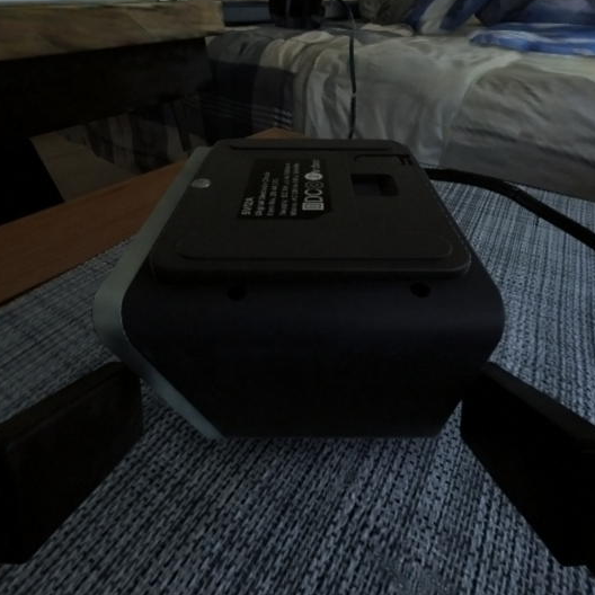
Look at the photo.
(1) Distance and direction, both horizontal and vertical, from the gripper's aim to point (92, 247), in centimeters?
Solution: left by 12.3 / up by 4.1
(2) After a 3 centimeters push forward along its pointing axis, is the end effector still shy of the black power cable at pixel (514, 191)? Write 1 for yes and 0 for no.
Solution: 0
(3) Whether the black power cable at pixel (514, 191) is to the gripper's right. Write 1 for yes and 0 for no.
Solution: 1
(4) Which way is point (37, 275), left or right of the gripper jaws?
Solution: left
